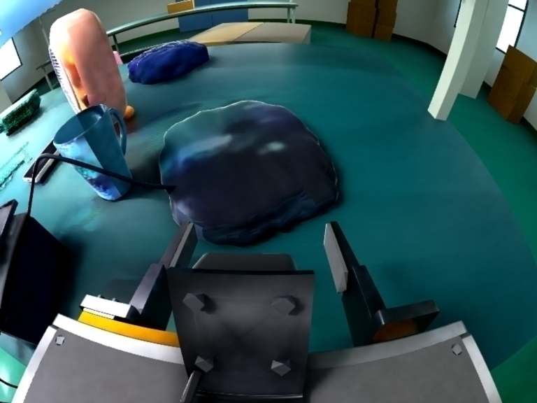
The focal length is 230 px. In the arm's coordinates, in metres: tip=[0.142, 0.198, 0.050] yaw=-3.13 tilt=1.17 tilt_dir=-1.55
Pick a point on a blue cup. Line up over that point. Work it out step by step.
Blue cup: at (91, 147)
Where the gripper would land: (264, 285)
Offset right in the picture ≈ -0.201 m
Offset up in the picture ≈ 0.106 m
Picture right, in the arm's axes = (cos(yaw), sin(yaw)) = (cos(-3.13), sin(-3.13)) = (-1.000, -0.012)
Picture up, in the arm's axes = (-sin(yaw), cos(yaw)) = (0.012, -1.000)
Move = offset right × picture right + offset up × picture up = -0.201 × (-1.000, -0.012) + 0.106 × (0.012, -1.000) = (0.202, -0.104) m
Goal = tip + move = (0.142, 0.198) + (0.202, -0.104) = (0.344, 0.094) m
Distance to move = √(0.202² + (-0.104)²) = 0.227 m
Lined up before the move (within 0.02 m)? 0.227 ≥ 0.02, so no
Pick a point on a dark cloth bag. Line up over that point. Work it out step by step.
Dark cloth bag: at (263, 157)
Where the gripper would land: (264, 285)
Offset right in the picture ≈ -0.001 m
Offset up in the picture ≈ 0.143 m
Picture right, in the arm's axes = (cos(yaw), sin(yaw)) = (cos(-3.13), sin(-3.13)) = (-1.000, -0.012)
Picture up, in the arm's axes = (-sin(yaw), cos(yaw)) = (0.012, -1.000)
Move = offset right × picture right + offset up × picture up = -0.001 × (-1.000, -0.012) + 0.143 × (0.012, -1.000) = (0.003, -0.143) m
Goal = tip + move = (0.142, 0.198) + (0.003, -0.143) = (0.145, 0.055) m
Distance to move = √(0.003² + (-0.143)²) = 0.143 m
Lined up before the move (within 0.02 m)? 0.143 ≥ 0.02, so no
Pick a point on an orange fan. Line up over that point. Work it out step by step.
Orange fan: at (90, 79)
Where the gripper would land: (264, 285)
Offset right in the picture ≈ -0.292 m
Offset up in the picture ≈ 0.253 m
Picture right, in the arm's axes = (cos(yaw), sin(yaw)) = (cos(-3.13), sin(-3.13)) = (-1.000, -0.012)
Picture up, in the arm's axes = (-sin(yaw), cos(yaw)) = (0.012, -1.000)
Move = offset right × picture right + offset up × picture up = -0.292 × (-1.000, -0.012) + 0.253 × (0.012, -1.000) = (0.295, -0.249) m
Goal = tip + move = (0.142, 0.198) + (0.295, -0.249) = (0.437, -0.051) m
Distance to move = √(0.295² + (-0.249)²) = 0.386 m
Lined up before the move (within 0.02 m)? 0.386 ≥ 0.02, so no
